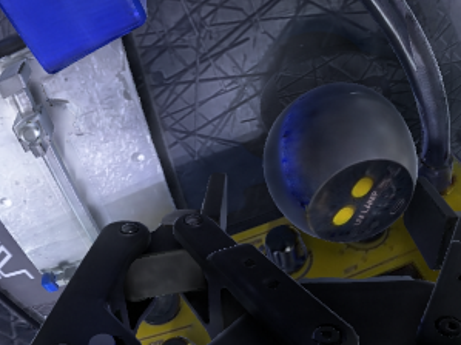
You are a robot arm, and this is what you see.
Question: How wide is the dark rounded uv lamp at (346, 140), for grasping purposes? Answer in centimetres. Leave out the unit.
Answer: 5.7

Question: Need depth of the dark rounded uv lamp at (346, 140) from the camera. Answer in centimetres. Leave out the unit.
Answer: 13.7

